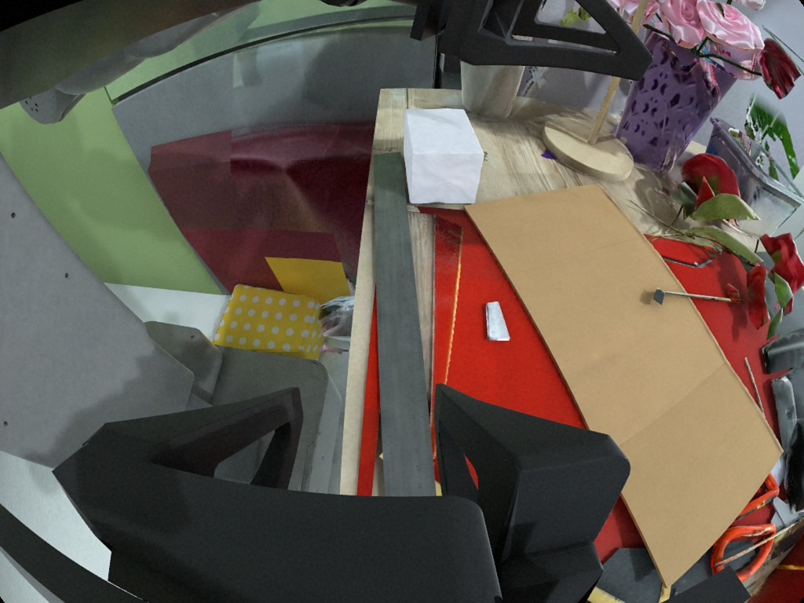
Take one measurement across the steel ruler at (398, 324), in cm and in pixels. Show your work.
Real size ≈ 2.7 cm
Endpoints: (377, 326), (419, 323)
Size in pixels = √((419 - 377)² + (326 - 323)²) = 42 px
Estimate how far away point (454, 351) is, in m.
0.215
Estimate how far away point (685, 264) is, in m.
0.258
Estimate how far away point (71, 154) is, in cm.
57.7
